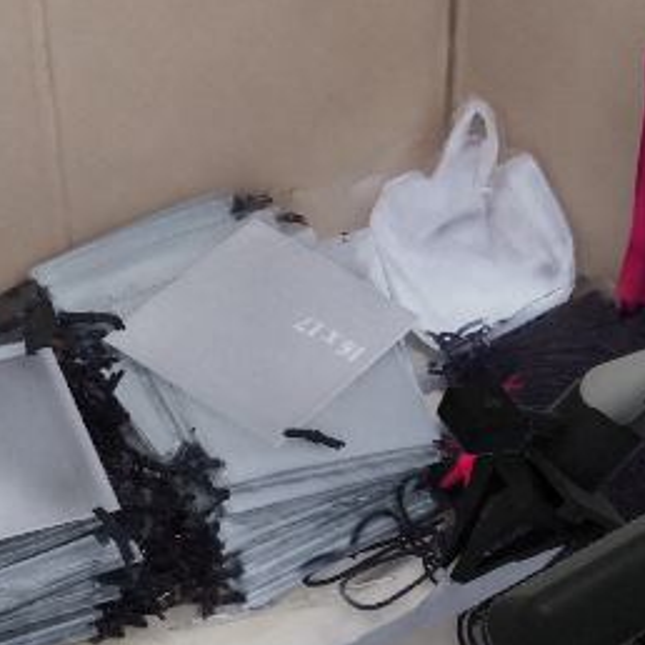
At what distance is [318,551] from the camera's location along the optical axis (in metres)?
1.722

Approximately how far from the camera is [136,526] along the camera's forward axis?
5.281 ft

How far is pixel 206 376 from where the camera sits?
67.98 inches

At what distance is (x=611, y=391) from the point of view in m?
1.470

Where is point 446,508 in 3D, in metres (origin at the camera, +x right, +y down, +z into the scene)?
(0.089, 0.134, 1.761)

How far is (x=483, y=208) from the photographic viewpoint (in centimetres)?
188.5

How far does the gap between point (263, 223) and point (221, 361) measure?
0.485 ft

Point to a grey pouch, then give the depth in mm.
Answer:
(296,348), 1750 mm

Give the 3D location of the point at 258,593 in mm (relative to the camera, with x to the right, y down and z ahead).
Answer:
(-45, 190, 1708)

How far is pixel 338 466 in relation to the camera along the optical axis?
1.689 meters

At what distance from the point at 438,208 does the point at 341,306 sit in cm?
14.3

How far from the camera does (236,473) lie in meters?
1.664

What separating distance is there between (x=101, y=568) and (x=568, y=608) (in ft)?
2.571

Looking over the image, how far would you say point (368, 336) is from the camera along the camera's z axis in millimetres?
1762

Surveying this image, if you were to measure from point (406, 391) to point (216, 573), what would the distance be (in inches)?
7.87
